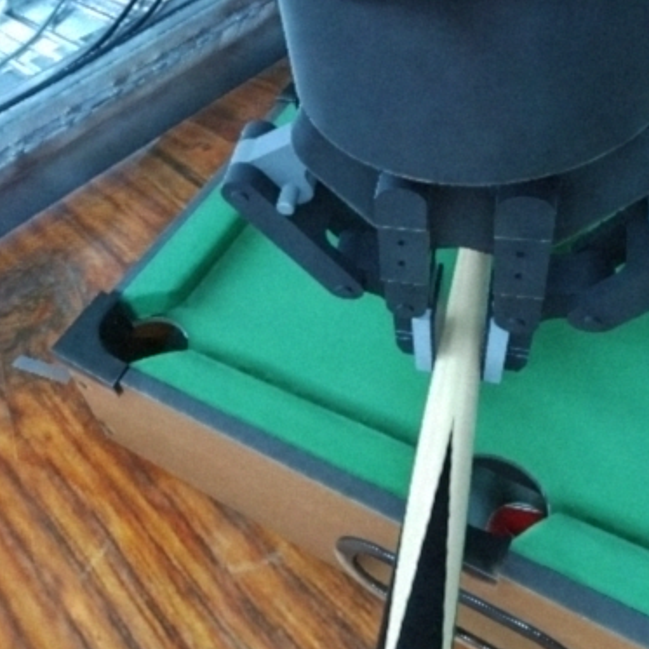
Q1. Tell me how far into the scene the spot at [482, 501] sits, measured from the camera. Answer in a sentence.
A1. It's 305 mm away.

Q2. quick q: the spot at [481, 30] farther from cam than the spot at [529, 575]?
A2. No

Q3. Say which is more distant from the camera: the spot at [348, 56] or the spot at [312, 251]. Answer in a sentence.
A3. That's the spot at [312, 251].

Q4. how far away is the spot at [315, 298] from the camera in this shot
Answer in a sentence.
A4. It's roughly 315 mm from the lens.

